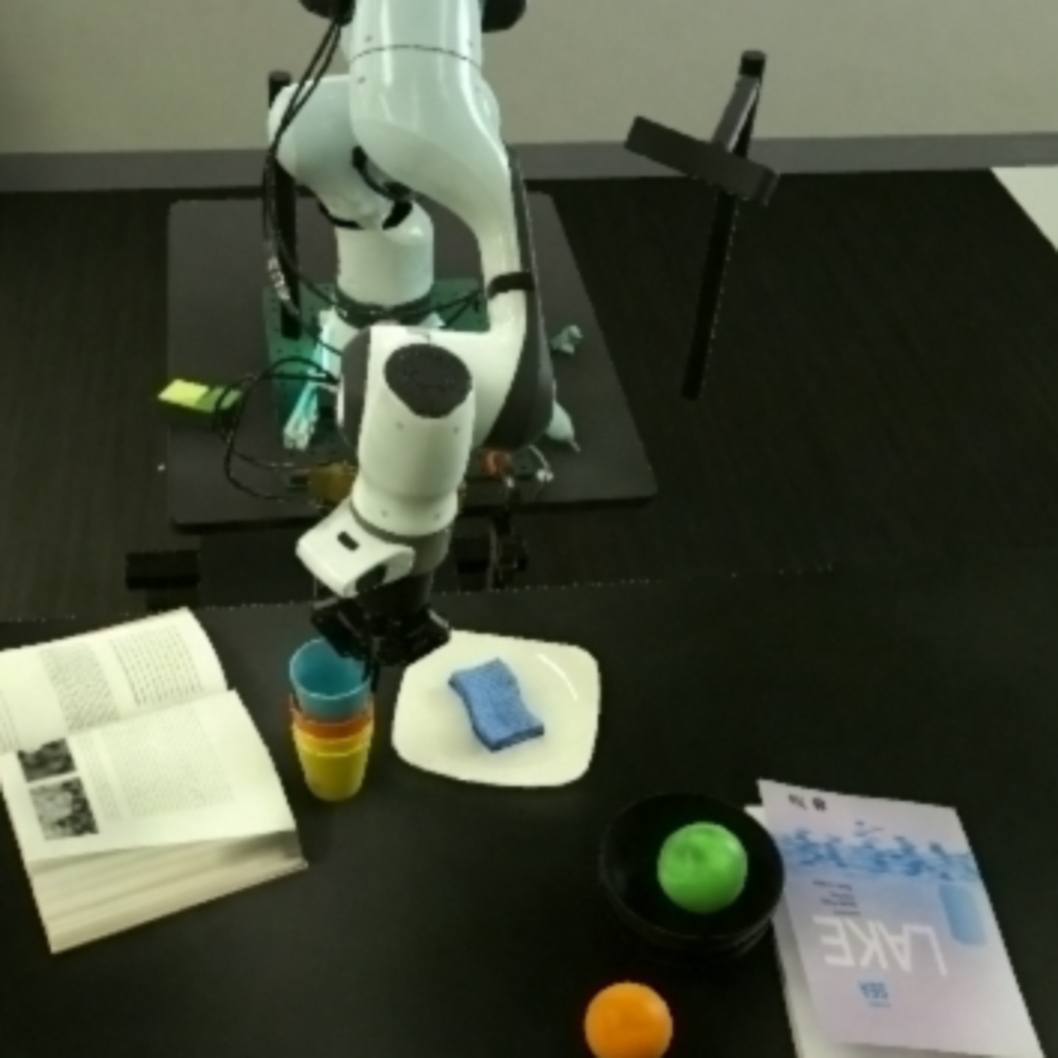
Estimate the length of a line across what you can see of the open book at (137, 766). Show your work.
Actual size ≈ 23.9 cm
Edges: (8, 807), (256, 729)
Size in pixels = sqrt((256 - 8)^2 + (807 - 729)^2) = 260 px
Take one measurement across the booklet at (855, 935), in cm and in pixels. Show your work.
Actual size ≈ 21.9 cm
Edges: (777, 953), (992, 906)
Size in pixels = sqrt((992 - 777)^2 + (953 - 906)^2) = 220 px
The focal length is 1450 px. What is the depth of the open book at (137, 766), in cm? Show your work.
Depth = focal length * actual size / size in pixels = 1450 * 23.9 / 260 = 133.3 cm
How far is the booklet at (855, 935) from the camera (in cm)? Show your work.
Depth = focal length * actual size / size in pixels = 1450 * 21.9 / 220 = 144.3 cm
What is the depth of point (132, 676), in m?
1.474
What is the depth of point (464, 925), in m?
1.360
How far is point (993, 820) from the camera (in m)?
1.484
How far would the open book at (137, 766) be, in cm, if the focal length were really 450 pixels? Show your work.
Depth = focal length * actual size / size in pixels = 450 * 23.9 / 260 = 41.4 cm
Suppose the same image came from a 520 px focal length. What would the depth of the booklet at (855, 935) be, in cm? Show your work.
Depth = focal length * actual size / size in pixels = 520 * 21.9 / 220 = 51.8 cm
